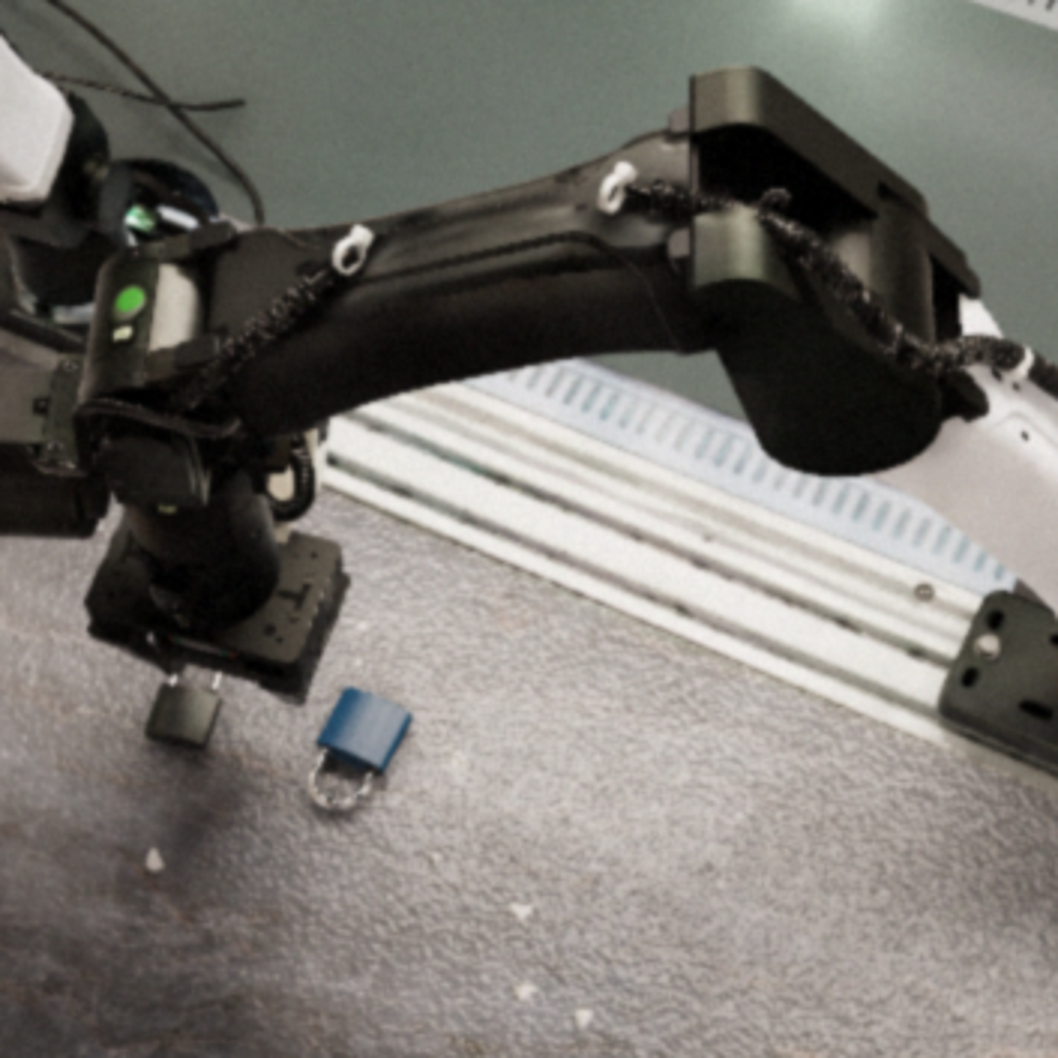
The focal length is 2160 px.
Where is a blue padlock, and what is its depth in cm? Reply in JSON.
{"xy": [358, 732], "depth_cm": 106.0}
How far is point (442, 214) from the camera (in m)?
0.756
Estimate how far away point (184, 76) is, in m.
1.261
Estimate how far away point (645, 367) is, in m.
1.155
